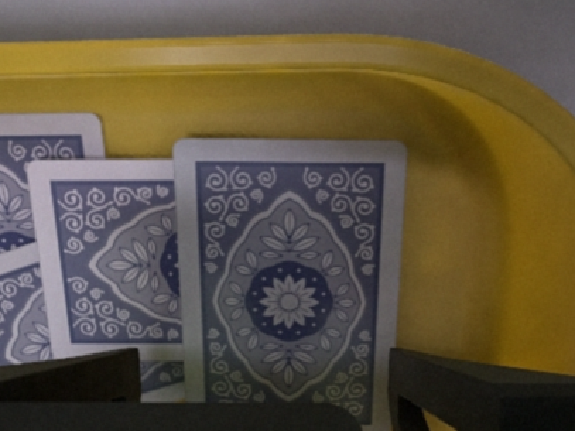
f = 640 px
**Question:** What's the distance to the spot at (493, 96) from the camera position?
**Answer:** 95 millimeters

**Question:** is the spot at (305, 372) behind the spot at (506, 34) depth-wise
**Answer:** Yes

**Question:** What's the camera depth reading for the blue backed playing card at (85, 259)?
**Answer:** 168 millimeters

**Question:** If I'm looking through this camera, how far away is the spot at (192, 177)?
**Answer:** 158 millimeters

